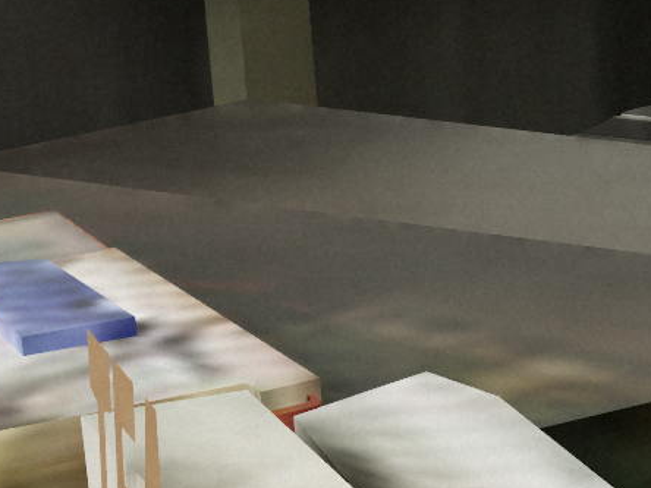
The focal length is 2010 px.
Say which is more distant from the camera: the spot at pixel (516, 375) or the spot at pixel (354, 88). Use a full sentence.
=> In terms of distance to the camera, between the spot at pixel (516, 375) and the spot at pixel (354, 88) the larger belongs to the spot at pixel (354, 88).
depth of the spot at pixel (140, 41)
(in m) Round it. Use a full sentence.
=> From where the picture was taken, the spot at pixel (140, 41) is about 1.5m away.
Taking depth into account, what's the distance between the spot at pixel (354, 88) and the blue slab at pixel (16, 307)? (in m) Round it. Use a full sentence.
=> The distance separating the spot at pixel (354, 88) and the blue slab at pixel (16, 307) is roughly 1.1m.
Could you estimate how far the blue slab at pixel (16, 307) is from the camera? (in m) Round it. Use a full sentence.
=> The blue slab at pixel (16, 307) has a depth from the camera of 0.6m.
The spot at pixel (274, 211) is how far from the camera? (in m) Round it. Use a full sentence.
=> The spot at pixel (274, 211) sits 0.9m from the camera.
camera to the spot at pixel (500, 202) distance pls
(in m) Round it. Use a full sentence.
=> From where the picture was taken, the spot at pixel (500, 202) is about 1.0m away.
